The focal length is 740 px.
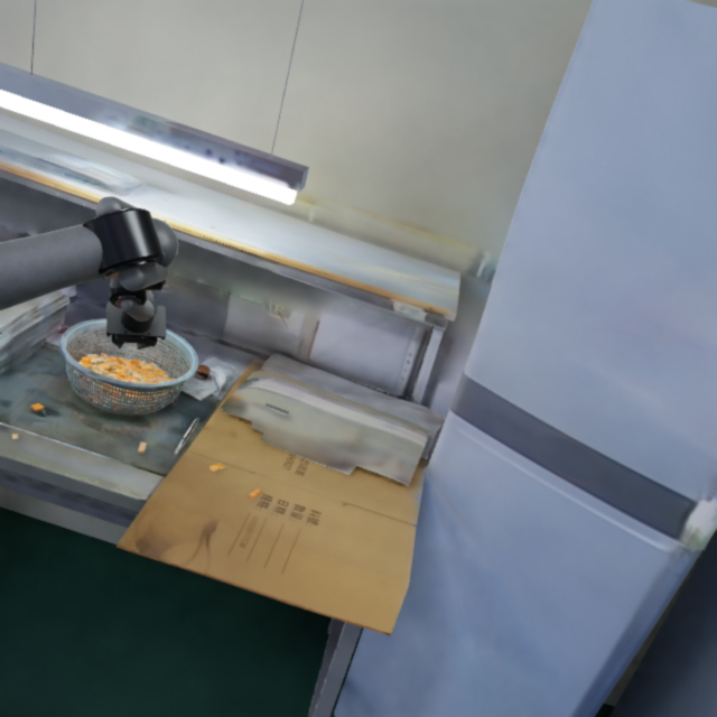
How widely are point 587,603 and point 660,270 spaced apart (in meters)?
0.65

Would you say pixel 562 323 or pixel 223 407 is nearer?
pixel 562 323

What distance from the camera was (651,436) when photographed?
1259 mm

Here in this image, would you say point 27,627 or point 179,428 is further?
point 27,627

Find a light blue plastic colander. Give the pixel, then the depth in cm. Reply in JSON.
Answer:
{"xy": [178, 342], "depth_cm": 158.3}

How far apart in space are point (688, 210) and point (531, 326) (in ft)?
1.06

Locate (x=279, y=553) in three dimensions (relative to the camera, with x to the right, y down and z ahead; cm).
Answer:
(-13.0, 32.2, 121.5)

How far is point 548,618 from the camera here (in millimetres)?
1459

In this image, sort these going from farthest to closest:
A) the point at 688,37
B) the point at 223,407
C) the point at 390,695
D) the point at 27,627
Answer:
the point at 27,627
the point at 390,695
the point at 223,407
the point at 688,37

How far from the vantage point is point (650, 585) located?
4.386 ft

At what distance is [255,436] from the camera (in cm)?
149.3

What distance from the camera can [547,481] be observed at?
1.38m

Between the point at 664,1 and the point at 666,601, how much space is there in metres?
1.00

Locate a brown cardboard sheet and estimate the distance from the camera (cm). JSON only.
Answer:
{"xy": [352, 546], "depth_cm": 127.6}

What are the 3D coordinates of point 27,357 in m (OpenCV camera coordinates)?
(-0.689, -0.001, 1.537)

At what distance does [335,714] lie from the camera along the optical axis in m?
1.88

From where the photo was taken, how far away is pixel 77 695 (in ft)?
5.75

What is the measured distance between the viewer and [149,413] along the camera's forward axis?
147.6 centimetres

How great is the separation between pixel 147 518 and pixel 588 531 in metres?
0.79
